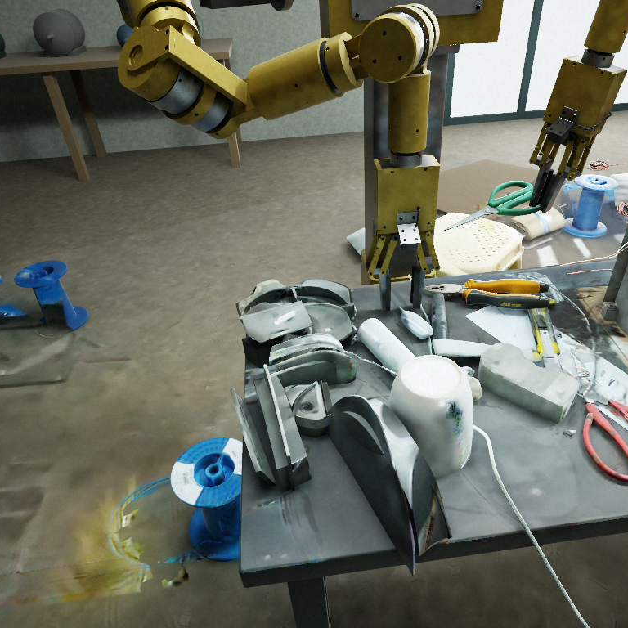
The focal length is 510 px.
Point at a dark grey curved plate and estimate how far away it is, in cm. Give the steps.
Location: (388, 443)
Edges: (346, 396), (435, 544)
Size in pixels = sqrt((435 - 346)^2 + (544 - 396)^2) = 173 px
Real size ≈ 17.4 cm
Depth = focal length * real size / size in pixels = 510 * 17.4 / 173 = 51.3 cm
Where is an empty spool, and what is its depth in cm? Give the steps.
Location: (49, 284)
Edges: (36, 263), (68, 333)
Size in pixels = sqrt((68 - 36)^2 + (333 - 263)^2) = 77 px
Real size ≈ 34.7 cm
Depth = focal length * real size / size in pixels = 510 * 34.7 / 77 = 229.8 cm
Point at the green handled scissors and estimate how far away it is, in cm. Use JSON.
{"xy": [495, 205], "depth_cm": 90.3}
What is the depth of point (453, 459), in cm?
54.8
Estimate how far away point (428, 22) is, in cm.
53.5
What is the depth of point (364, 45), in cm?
52.2
